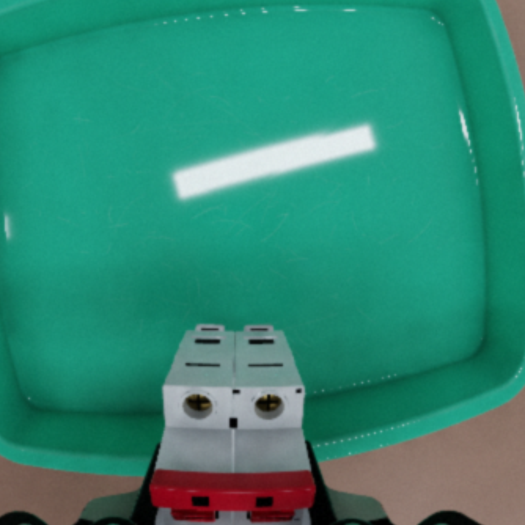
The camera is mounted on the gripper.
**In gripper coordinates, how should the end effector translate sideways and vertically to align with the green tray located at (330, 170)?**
5.0 centimetres right; 10.4 centimetres up

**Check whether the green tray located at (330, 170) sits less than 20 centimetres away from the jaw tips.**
Yes

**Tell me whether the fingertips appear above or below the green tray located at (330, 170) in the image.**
Below

